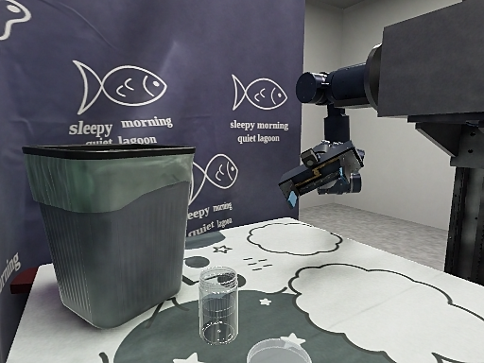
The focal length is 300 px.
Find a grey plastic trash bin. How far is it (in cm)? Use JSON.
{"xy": [128, 252], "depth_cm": 45.5}
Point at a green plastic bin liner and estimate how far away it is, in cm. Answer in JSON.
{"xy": [67, 185], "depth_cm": 40.9}
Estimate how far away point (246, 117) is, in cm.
96.5
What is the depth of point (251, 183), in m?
1.017
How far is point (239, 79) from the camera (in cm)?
93.2
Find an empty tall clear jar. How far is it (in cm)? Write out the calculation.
Location: (221, 319)
Opposite edges: (199, 305), (237, 305)
Size in the image = 237 − 199 = 38 px
True size ≈ 5.6 cm
Distance = focal length × true size / size in the image = 300 × 5.6 / 38 = 44.2 cm
